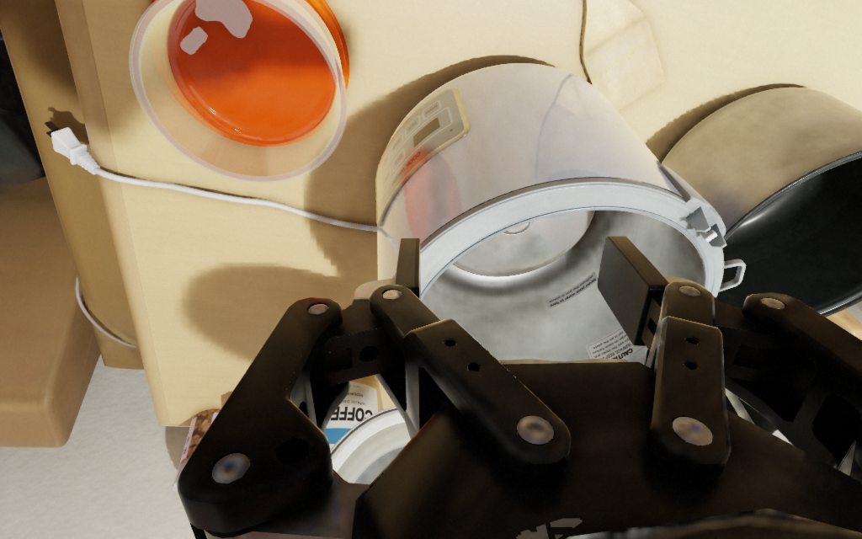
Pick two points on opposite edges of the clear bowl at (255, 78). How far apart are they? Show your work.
True size ≈ 15.1 cm
Edge pixels: (134, 91), (346, 91)
Size in the image = 346 − 134 = 212 px
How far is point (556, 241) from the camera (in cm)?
48.8
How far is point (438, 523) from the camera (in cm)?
6.8
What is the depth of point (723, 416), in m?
0.078
